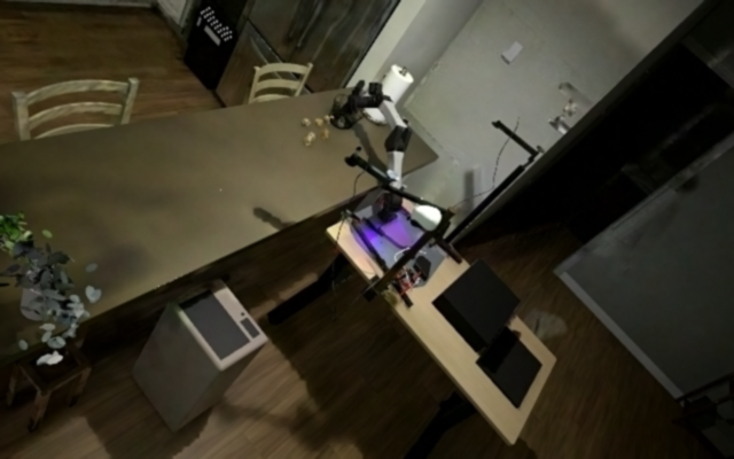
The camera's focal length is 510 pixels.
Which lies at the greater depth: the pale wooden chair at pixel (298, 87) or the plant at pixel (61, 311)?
The pale wooden chair
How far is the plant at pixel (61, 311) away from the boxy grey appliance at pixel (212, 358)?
~0.8 m
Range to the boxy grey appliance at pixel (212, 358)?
~1.8 m
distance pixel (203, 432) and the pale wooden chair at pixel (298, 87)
~1.9 m
